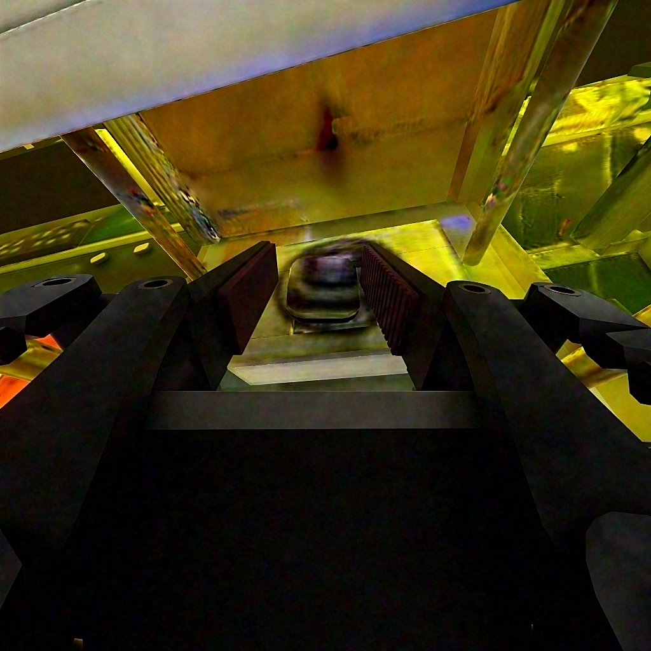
By how much, and which way, is the spot at [268, 158] off to the side of the gripper?
47 mm to the left.
wrist camera: gripper needs up or down to point at the spot at [434, 59]?
Up.
find the forward offset of the spot at [268, 158] from the fingertips along the tool axis
129 mm.
Measure the gap from the fingertips to the spot at [372, 135].
155 mm.
What's the camera depth reading for the spot at [434, 59]?
155 mm.
Compute the up-down displacement of the spot at [268, 158] from the gripper's pointing axis in the gripper's own frame.
63 mm up.
Tell me the sideways offset of the spot at [434, 59] relative to the end effector.
85 mm to the right.
